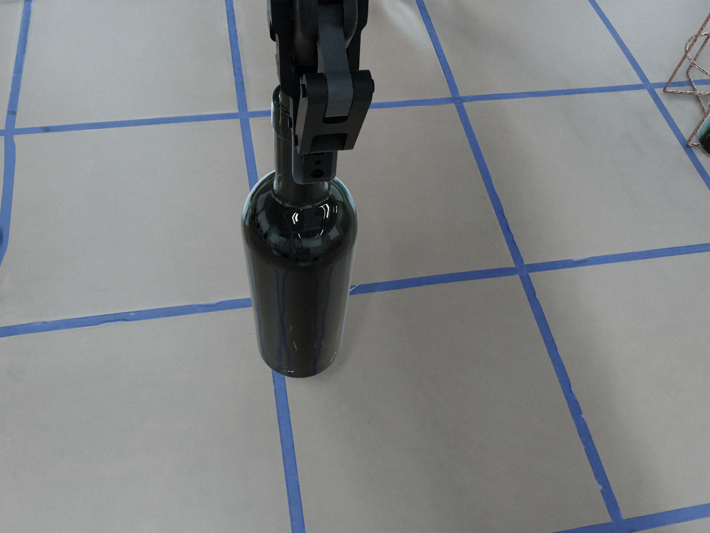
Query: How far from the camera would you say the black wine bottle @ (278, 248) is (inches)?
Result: 14.7
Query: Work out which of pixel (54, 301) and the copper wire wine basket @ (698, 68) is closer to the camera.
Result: pixel (54, 301)
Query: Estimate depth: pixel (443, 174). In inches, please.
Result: 27.5
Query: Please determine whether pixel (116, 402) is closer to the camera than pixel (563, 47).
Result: Yes
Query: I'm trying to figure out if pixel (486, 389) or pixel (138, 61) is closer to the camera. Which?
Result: pixel (486, 389)
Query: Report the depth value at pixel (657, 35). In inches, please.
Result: 34.3
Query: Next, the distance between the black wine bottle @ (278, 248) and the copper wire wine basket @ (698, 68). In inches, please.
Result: 23.5
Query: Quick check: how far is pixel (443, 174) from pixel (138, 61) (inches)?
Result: 14.8
